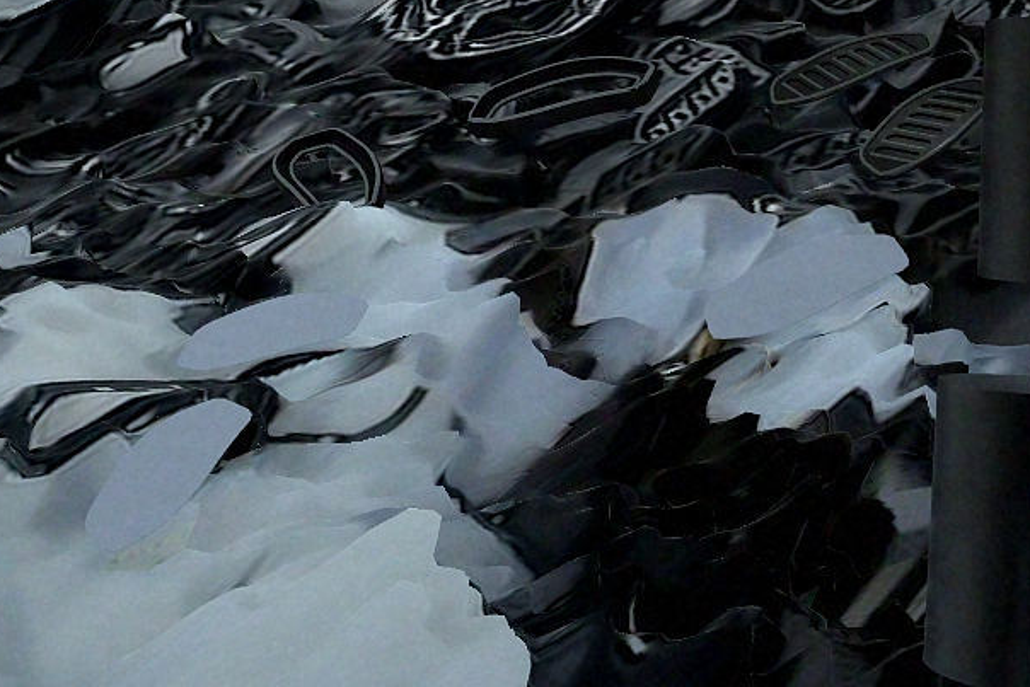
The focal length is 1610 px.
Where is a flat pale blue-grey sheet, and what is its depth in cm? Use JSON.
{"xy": [775, 290], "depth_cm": 41.5}
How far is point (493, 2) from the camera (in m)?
0.61
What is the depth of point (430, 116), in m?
0.56
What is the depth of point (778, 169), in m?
0.47
